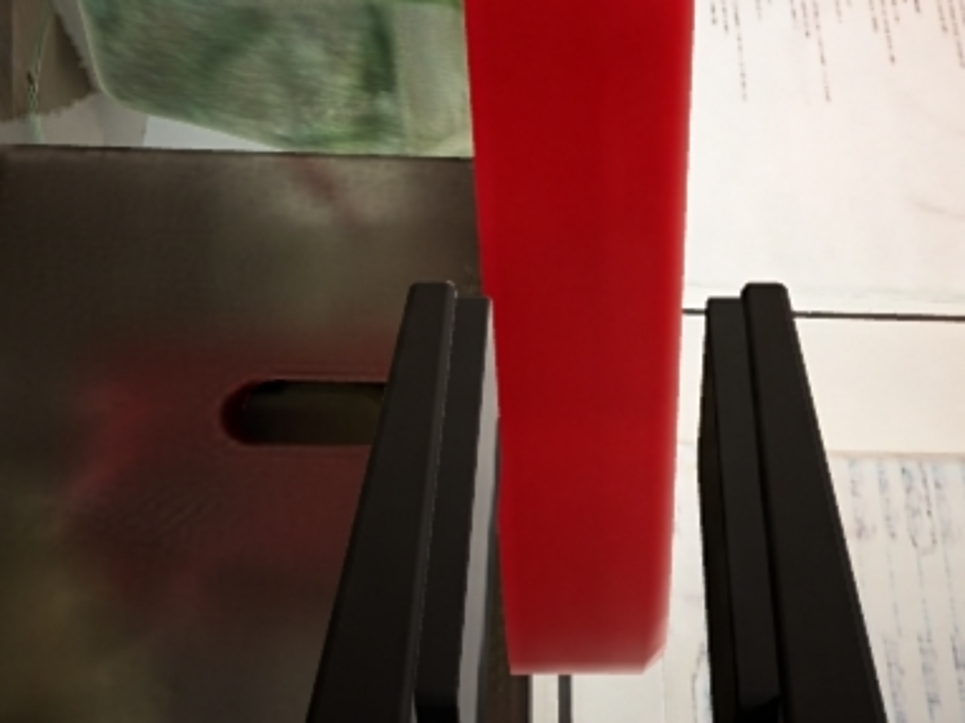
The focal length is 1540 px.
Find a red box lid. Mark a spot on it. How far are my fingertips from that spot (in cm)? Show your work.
Where the fingertips would meet: at (598, 379), depth ≈ 14.3 cm
Red box lid: at (572, 297), depth ≈ 15.2 cm
Forward = object depth - fingertip depth = 15.2 - 14.3 = 0.9 cm
Right of the fingertips ≈ -0.3 cm
Down from the fingertips ≈ -0.7 cm
Distance = sqrt(forward^2 + right^2 + down^2) = sqrt(0.9^2 + (-0.3)^2 + (-0.7)^2) = 1.2 cm
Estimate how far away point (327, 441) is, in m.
0.412
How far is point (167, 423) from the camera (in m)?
0.404
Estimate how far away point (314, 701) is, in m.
0.104
